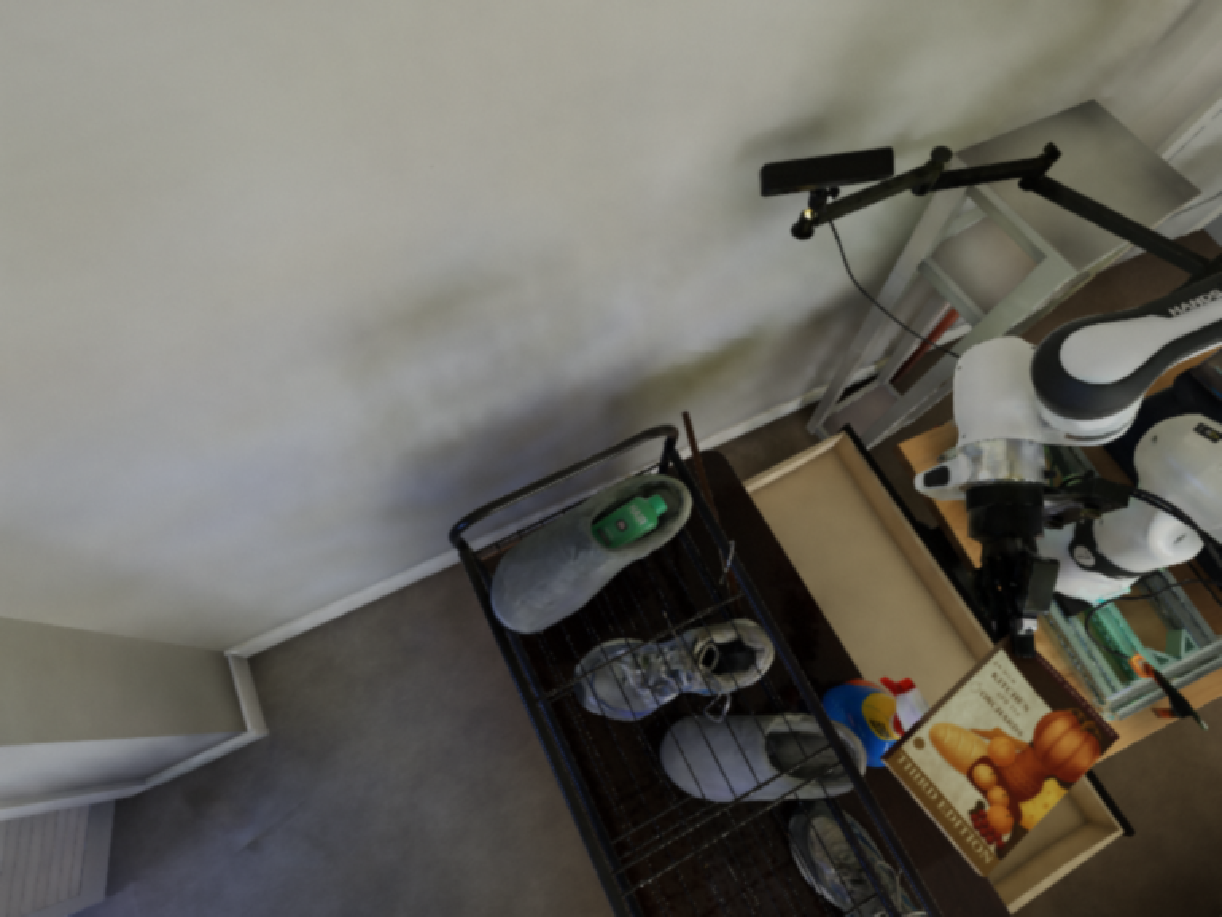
Please report the distance between the lens and the grey slipper at <544, 556>. In centimeters, please. A rough figure will do. Number only.
73
need distance the grey slipper at <544, 556> to the book at <990, 750>
In centimeters, please. A rough figure will do. Number only.
49
Estimate the actual length of the book at <990, 750>. In centimeters, please. A rough figure will do. Number only.
20
